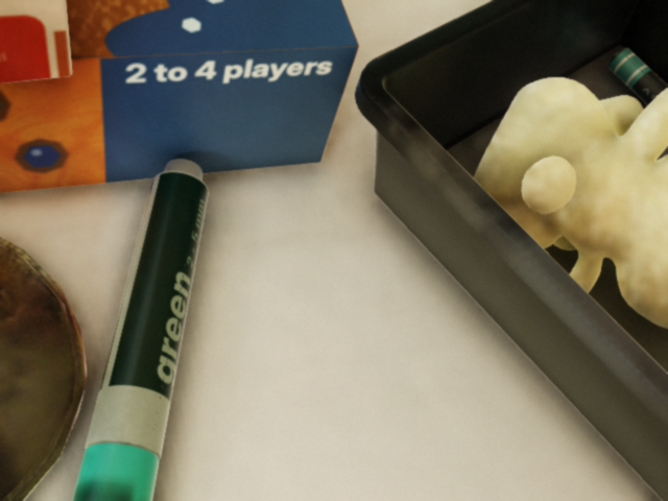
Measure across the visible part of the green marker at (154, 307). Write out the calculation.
True span ≈ 1.7 cm
Endpoints: (122, 301), (186, 313)
Apparent span = sqrt((186 - 122)^2 + (313 - 301)^2) = 65 px
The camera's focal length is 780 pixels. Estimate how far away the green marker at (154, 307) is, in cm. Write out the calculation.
Depth = focal length * true span / apparent span = 780 * 1.7 / 65 = 20.4 cm
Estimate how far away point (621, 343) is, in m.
0.185
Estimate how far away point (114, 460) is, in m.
0.178
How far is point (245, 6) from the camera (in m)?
0.213
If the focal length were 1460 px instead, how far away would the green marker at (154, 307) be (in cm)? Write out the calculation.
Depth = focal length * true span / apparent span = 1460 * 1.7 / 65 = 38.2 cm
